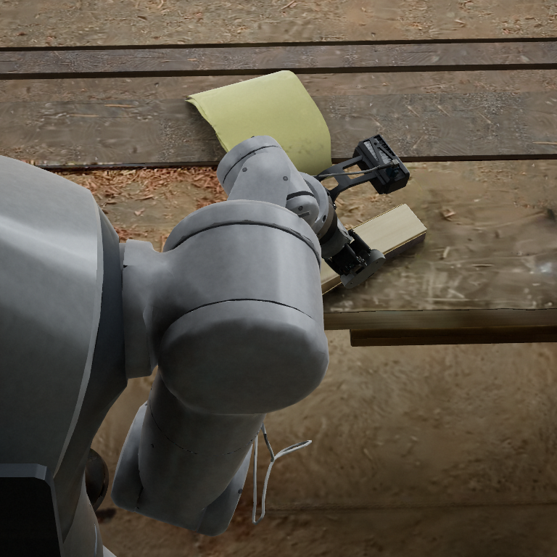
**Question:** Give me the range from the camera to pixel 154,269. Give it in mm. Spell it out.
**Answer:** seven hundred eighteen millimetres

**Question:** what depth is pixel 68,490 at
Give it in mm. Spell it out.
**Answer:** seven hundred ninety-two millimetres

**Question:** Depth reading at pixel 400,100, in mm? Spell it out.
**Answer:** one thousand five hundred thirty-eight millimetres

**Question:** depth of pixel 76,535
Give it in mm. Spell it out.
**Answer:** nine hundred twelve millimetres

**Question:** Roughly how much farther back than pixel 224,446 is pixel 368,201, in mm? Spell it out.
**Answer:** six hundred fifteen millimetres

